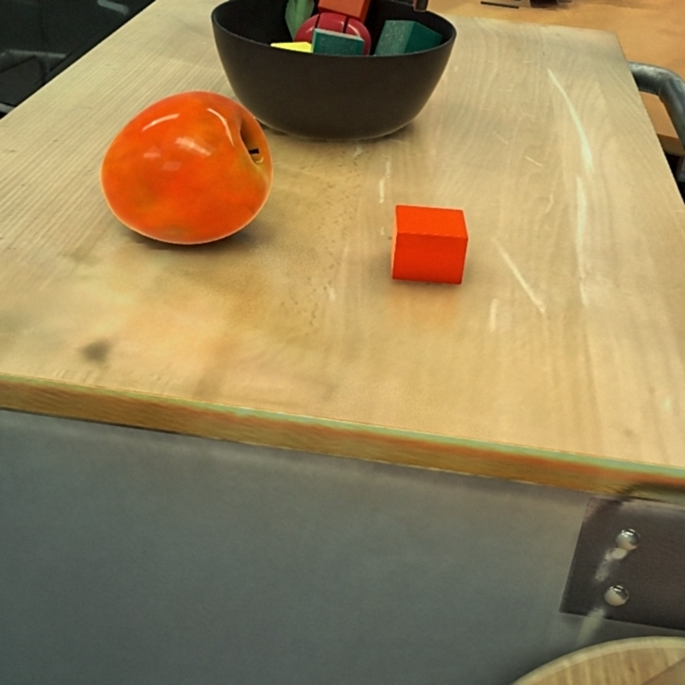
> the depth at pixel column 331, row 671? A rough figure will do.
About 48cm.
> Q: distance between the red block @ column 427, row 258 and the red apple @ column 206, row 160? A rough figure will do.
About 12cm.
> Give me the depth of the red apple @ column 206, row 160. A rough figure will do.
About 48cm.
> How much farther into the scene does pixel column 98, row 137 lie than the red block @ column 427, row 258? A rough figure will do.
About 15cm.
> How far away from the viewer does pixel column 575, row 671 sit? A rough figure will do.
About 41cm.
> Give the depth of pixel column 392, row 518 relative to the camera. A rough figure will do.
About 43cm.
